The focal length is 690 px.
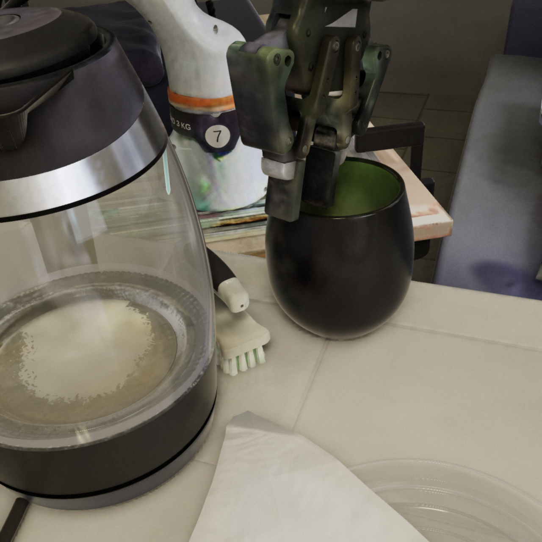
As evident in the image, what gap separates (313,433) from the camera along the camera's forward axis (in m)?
0.422

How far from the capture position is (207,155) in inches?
36.76

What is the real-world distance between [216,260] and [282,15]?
17.2 cm

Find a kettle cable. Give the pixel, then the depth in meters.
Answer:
[20,504], 0.381 meters

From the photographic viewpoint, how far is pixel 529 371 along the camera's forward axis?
456 mm

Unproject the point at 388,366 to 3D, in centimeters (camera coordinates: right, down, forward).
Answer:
(8.0, 6.5, 46.7)

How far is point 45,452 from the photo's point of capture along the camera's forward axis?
1.116ft

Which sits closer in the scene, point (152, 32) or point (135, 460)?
point (135, 460)

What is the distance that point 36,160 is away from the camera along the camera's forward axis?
0.896ft

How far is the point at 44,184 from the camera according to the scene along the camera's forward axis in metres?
0.276

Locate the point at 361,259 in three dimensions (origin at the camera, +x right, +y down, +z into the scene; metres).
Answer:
(0.057, -0.007, 0.428)

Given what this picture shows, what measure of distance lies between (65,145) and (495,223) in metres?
1.384

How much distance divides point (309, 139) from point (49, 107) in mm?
157

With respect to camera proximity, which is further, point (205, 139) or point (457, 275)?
point (457, 275)

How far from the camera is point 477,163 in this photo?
69.35 inches

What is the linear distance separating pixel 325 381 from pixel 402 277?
0.282ft

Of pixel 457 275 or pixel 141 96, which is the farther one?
pixel 457 275

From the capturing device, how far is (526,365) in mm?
461
